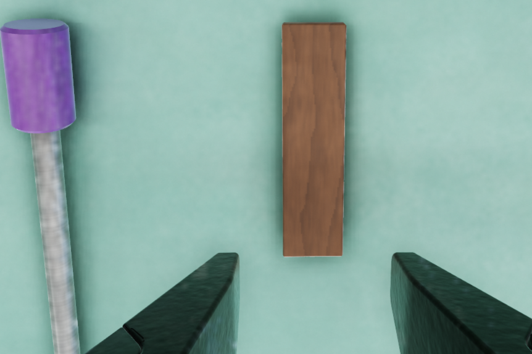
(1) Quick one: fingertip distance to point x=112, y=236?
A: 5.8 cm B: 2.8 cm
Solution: A
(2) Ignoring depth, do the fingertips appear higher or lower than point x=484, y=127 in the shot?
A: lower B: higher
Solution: A
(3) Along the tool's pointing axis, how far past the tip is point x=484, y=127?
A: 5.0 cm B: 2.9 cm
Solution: B
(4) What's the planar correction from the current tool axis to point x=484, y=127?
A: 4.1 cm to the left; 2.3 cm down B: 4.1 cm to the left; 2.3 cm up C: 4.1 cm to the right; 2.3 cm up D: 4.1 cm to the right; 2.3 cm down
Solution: C
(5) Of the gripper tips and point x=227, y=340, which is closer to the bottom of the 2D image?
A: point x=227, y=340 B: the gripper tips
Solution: A
